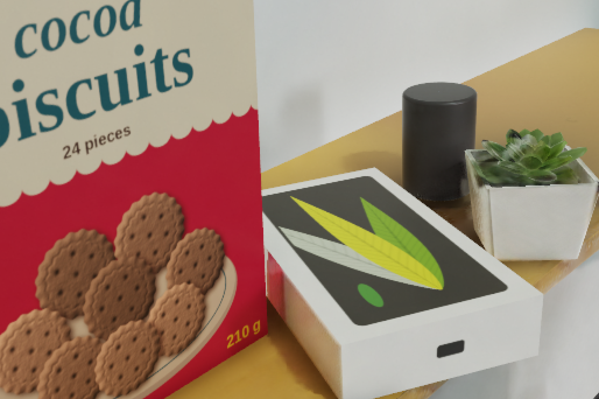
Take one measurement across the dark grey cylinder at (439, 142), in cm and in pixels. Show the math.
Physical size ≈ 7.0 cm
Edge pixels: (439, 81), (439, 200)
Apparent size = 200 - 81 = 119 px
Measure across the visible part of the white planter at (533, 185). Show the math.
Physical size ≈ 6.3 cm
Edge pixels: (532, 131), (536, 260)
Apparent size = √((536 - 532)² + (260 - 131)²) = 129 px
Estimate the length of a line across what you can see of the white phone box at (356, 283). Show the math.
Physical size ≈ 9.5 cm
Edge pixels: (274, 305), (484, 250)
Apparent size = √((484 - 274)² + (305 - 250)²) = 217 px
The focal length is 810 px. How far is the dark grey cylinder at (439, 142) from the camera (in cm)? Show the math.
Depth = focal length × physical size / apparent size = 810 × 7.0 / 119 = 47.6 cm
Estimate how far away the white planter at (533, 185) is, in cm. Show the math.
Depth = focal length × physical size / apparent size = 810 × 6.3 / 129 = 39.6 cm
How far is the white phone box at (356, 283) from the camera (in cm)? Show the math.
Depth = focal length × physical size / apparent size = 810 × 9.5 / 217 = 35.5 cm
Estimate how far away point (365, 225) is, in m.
0.38
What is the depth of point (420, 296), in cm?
32.1
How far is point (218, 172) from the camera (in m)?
0.31
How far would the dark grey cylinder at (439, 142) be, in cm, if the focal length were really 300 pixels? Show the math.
Depth = focal length × physical size / apparent size = 300 × 7.0 / 119 = 17.6 cm
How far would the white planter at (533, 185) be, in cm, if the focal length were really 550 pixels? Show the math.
Depth = focal length × physical size / apparent size = 550 × 6.3 / 129 = 26.9 cm
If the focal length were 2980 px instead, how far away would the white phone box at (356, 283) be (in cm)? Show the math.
Depth = focal length × physical size / apparent size = 2980 × 9.5 / 217 = 130.5 cm
